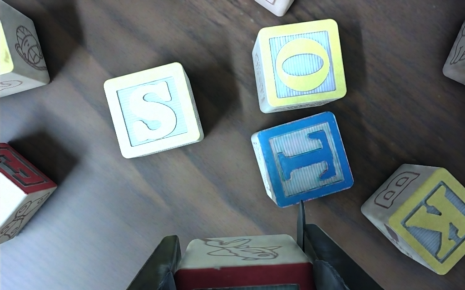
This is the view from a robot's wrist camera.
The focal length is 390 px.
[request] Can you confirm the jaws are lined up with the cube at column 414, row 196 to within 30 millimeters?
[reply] no
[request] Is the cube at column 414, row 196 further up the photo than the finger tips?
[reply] yes
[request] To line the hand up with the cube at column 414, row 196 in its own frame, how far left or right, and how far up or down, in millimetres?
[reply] 67 to the right, then 17 down
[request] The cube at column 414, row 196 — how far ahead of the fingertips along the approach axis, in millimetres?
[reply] 42
